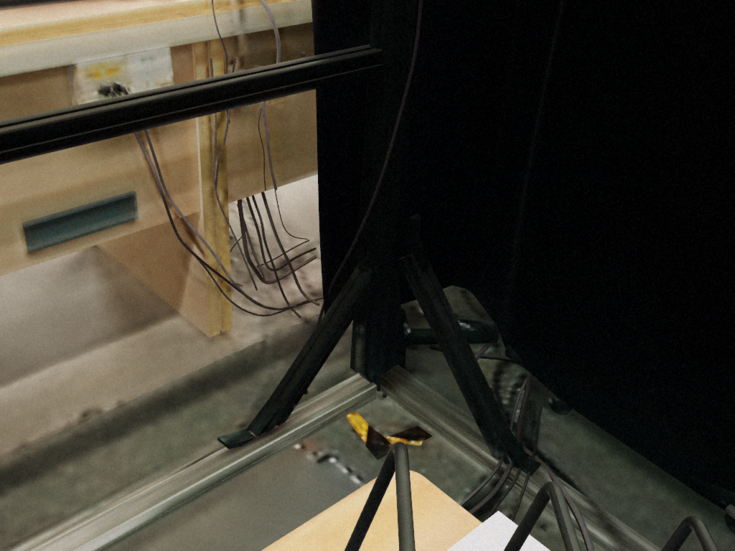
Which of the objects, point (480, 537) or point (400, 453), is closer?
point (400, 453)

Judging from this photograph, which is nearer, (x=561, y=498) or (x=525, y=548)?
(x=561, y=498)

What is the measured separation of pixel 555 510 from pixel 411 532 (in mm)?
57

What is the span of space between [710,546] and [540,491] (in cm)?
5.5

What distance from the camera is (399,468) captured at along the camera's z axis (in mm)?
245

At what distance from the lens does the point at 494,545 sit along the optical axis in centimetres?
59.4

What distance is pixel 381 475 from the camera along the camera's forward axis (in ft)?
0.863

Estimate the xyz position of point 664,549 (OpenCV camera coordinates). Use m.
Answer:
(0.103, 0.095, 0.281)

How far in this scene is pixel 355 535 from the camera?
0.901 feet

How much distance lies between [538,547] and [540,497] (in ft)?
1.170

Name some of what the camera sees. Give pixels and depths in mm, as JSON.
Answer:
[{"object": "black wire rack", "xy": [398, 453], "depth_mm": 251}]

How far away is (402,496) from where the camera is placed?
0.234 metres

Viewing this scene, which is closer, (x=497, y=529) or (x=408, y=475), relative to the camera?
(x=408, y=475)

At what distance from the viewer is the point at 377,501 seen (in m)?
0.267

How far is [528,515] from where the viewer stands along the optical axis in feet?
0.892

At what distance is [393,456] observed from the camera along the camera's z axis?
0.259 meters

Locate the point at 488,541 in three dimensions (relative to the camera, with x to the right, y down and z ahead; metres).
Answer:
(0.089, 0.196, 0.597)
